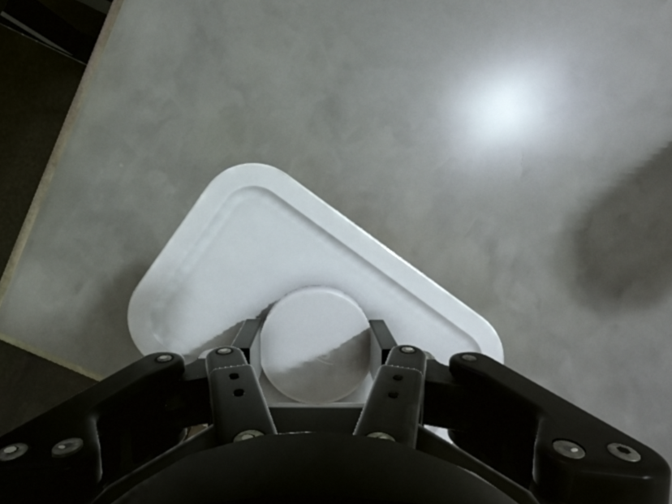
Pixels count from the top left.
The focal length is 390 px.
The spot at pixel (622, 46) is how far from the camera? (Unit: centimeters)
36.3 cm
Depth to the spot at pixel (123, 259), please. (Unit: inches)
14.3 in
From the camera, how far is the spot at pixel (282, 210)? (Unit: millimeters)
171 mm
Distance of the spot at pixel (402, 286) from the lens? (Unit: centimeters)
17.7 cm
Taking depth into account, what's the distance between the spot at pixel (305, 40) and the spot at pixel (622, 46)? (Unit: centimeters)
29.4 cm
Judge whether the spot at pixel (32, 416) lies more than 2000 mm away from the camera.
no
